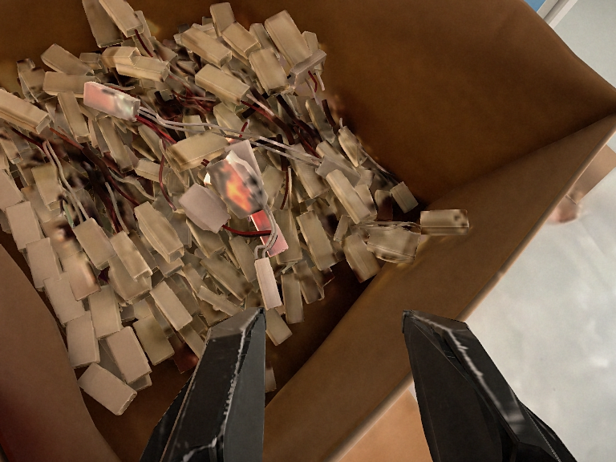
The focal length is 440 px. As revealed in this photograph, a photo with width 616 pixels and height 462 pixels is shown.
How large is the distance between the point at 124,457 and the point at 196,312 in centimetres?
8.8

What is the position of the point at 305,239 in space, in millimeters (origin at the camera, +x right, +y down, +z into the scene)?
(-1, 5, 262)

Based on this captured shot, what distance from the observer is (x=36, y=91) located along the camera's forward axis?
0.261 m

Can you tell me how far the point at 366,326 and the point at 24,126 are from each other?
0.200 metres

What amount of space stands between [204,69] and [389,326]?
0.586 feet

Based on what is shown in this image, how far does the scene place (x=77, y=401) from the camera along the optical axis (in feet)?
0.587

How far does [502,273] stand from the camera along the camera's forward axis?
0.478ft

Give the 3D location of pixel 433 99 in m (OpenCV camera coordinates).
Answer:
(0.080, -0.084, 0.281)

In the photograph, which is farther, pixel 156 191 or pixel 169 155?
pixel 156 191

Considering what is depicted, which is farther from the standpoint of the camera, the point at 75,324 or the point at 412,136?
the point at 412,136

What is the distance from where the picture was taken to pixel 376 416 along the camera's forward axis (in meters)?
0.116

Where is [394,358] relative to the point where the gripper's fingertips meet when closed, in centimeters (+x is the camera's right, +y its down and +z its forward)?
(2.2, 1.9, 3.5)

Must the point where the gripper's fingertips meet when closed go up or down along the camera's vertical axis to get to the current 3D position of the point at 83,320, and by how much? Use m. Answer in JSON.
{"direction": "down", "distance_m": 0.020}

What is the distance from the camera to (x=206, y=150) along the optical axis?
22.5 centimetres

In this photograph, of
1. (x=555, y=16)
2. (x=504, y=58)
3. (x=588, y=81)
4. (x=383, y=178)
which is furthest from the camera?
(x=555, y=16)

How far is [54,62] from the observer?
0.884 feet

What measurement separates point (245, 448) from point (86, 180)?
0.211m

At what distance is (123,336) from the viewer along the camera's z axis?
208 mm

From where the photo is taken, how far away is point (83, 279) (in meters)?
0.213

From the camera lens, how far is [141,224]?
21.9cm

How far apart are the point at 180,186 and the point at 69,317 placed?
0.084 metres

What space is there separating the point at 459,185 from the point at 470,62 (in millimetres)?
92

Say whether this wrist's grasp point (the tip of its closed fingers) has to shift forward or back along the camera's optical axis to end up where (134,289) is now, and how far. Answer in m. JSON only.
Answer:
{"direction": "forward", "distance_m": 0.096}

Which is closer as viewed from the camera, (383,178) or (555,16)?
(383,178)

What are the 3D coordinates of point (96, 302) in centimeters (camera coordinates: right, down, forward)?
(-10.1, 3.4, 21.0)

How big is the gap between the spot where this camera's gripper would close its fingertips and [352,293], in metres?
0.200

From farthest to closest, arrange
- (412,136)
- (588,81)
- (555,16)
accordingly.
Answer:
1. (555,16)
2. (412,136)
3. (588,81)
